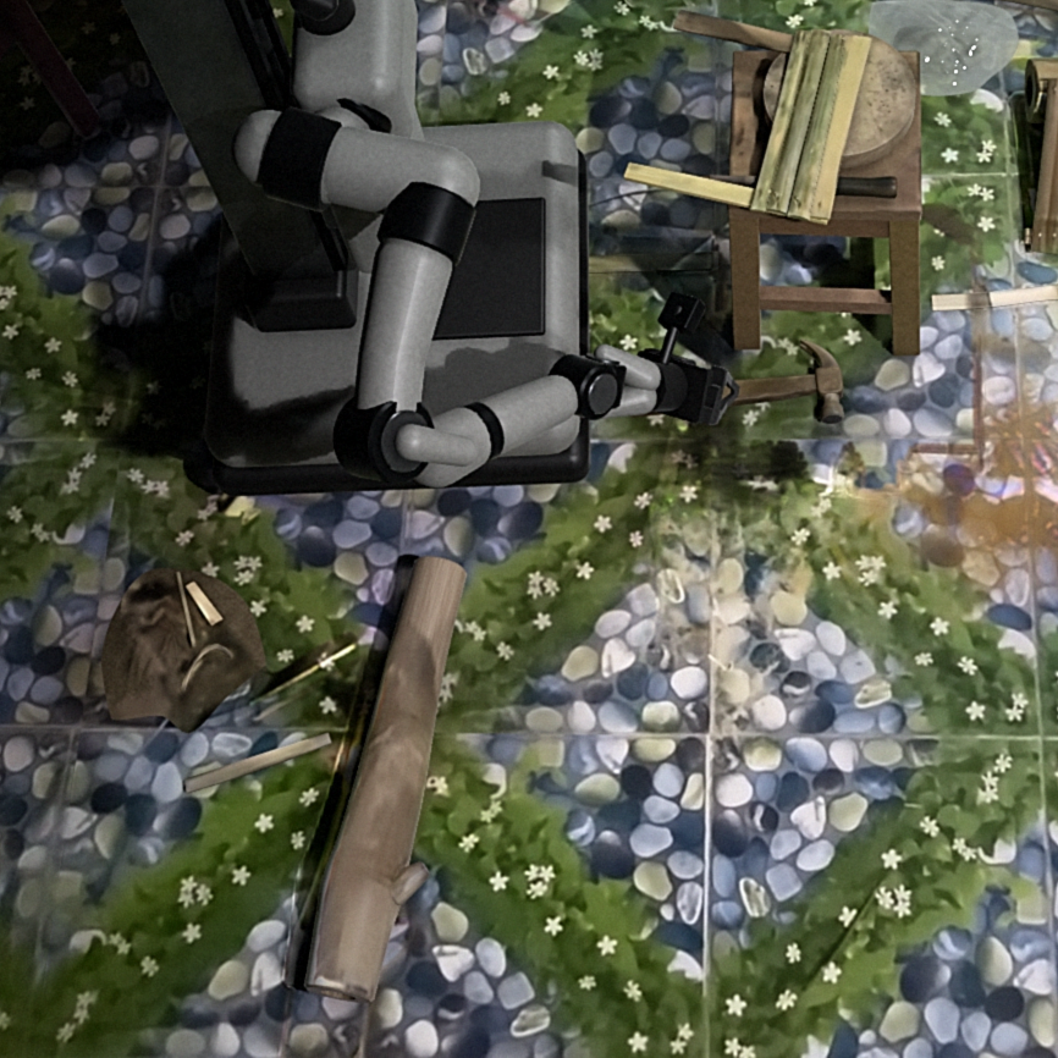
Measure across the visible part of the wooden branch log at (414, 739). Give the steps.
Actual size ≈ 54.7 cm
Edges: (339, 999), (464, 570)
Size in the image = √((464 - 339)² + (999 - 570)²) = 447 px
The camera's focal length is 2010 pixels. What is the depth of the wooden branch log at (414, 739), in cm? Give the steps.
Depth = focal length · actual size / size in the image = 2010 · 54.7 / 447 = 246.0 cm
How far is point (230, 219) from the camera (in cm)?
235.1
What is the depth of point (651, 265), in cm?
275.0
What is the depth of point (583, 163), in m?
2.730
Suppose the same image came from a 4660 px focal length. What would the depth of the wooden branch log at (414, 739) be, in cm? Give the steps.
Depth = focal length · actual size / size in the image = 4660 · 54.7 / 447 = 570.3 cm
